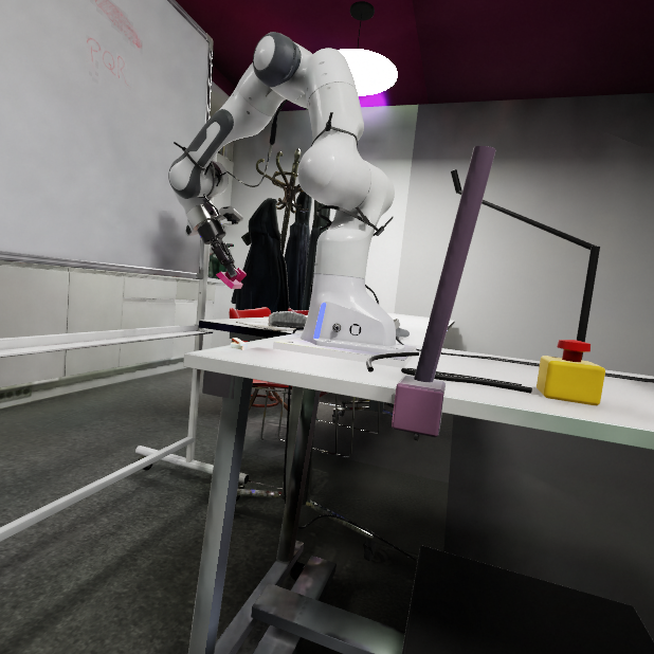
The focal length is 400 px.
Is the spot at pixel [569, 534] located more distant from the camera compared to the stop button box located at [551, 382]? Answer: yes
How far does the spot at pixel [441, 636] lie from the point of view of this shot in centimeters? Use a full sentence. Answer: From the lens, the spot at pixel [441, 636] is about 77 cm away.
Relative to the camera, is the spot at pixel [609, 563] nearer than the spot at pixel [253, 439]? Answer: yes
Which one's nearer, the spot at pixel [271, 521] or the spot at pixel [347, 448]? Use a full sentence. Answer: Checking the spot at pixel [271, 521] against the spot at pixel [347, 448], the one with less depth is the spot at pixel [271, 521].
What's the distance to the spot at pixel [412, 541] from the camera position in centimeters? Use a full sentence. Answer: The spot at pixel [412, 541] has a depth from the camera of 147 cm.
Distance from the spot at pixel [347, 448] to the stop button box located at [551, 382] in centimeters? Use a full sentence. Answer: distance from the stop button box located at [551, 382] to the spot at pixel [347, 448] is roughly 185 cm
